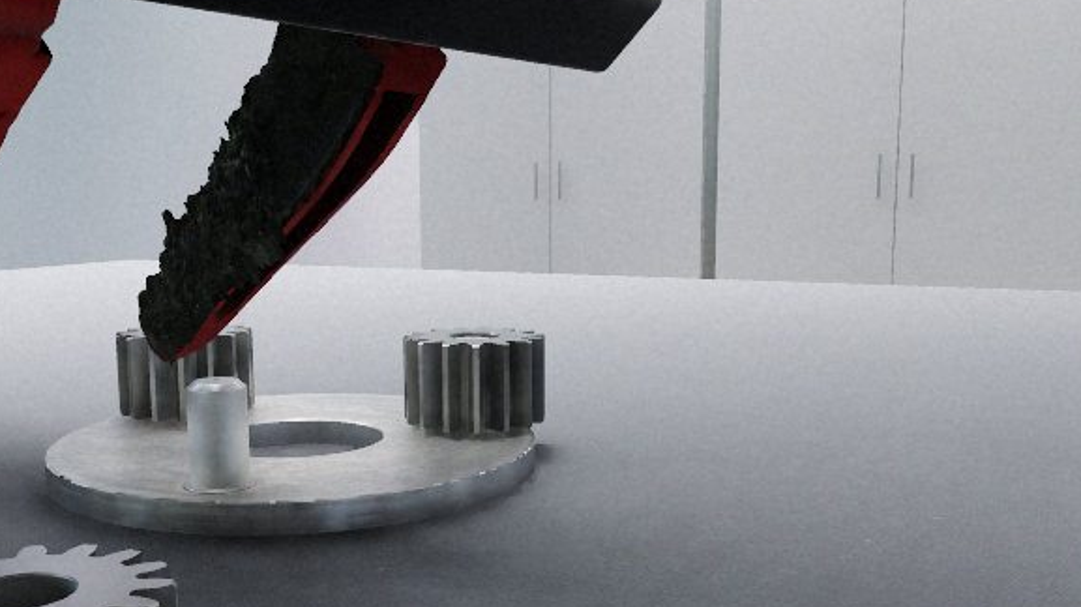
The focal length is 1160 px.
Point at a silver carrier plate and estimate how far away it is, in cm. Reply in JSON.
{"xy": [259, 499], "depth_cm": 26.9}
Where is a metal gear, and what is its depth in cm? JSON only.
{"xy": [452, 386], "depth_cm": 32.9}
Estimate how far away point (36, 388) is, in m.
0.467
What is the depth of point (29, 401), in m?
0.439
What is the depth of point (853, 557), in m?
0.247
